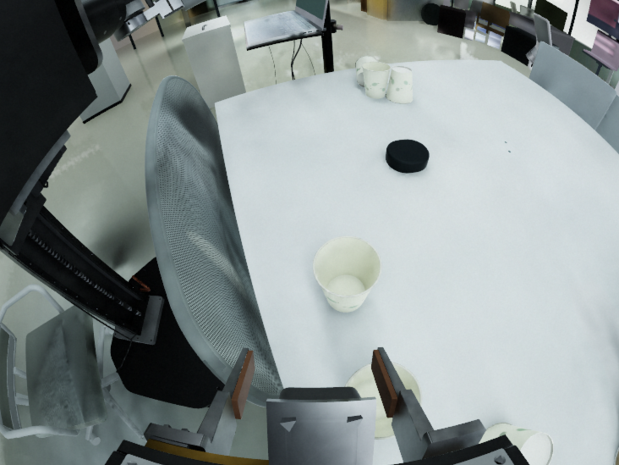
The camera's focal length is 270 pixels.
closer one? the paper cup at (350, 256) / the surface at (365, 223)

paper cup at (350, 256)

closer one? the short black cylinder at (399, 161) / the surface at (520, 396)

surface at (520, 396)

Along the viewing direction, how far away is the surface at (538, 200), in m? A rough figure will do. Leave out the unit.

0.41

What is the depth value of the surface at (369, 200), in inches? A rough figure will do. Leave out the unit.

17

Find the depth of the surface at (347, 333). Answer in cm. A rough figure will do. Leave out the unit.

33

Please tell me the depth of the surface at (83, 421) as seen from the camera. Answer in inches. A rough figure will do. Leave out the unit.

20

